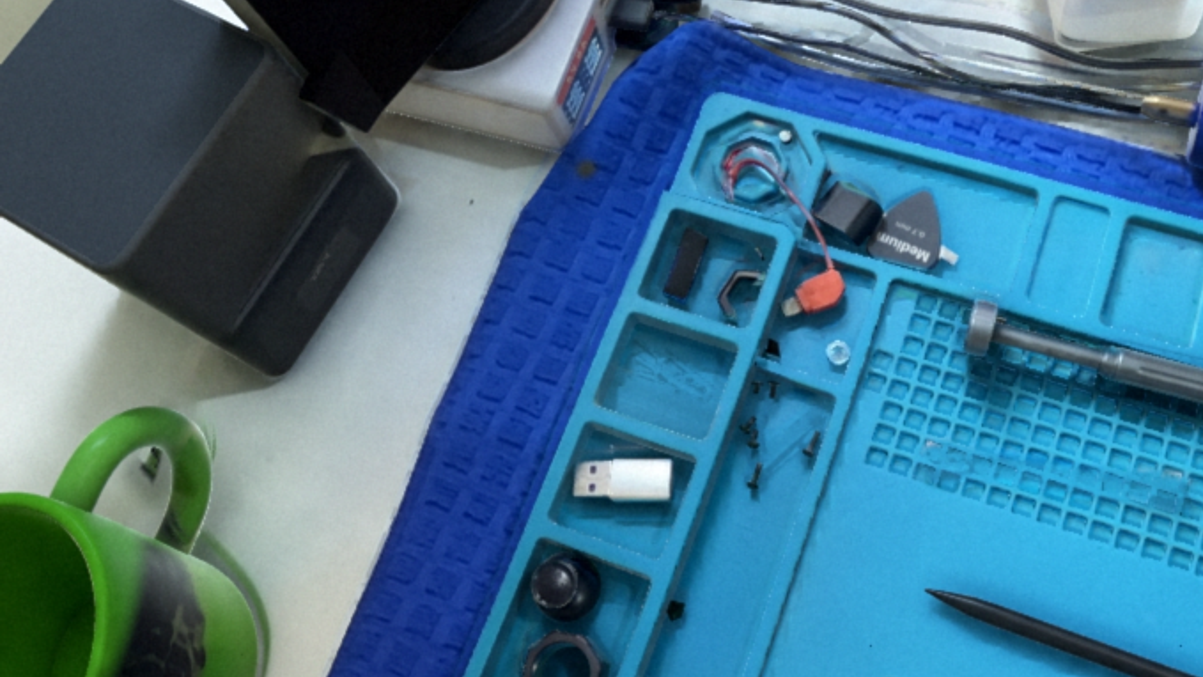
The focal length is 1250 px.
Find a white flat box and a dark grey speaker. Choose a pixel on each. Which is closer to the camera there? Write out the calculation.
White flat box: at (546, 103), depth ≈ 44.7 cm
Dark grey speaker: at (153, 98), depth ≈ 38.3 cm
Compare the depths: 38.3 < 44.7
Closer to the camera: dark grey speaker
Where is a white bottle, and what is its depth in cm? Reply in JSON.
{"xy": [1104, 4], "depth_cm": 43.1}
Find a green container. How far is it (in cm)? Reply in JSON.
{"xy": [114, 674], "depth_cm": 33.8}
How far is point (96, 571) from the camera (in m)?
0.342
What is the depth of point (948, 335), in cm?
42.3
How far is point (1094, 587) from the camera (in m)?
0.384
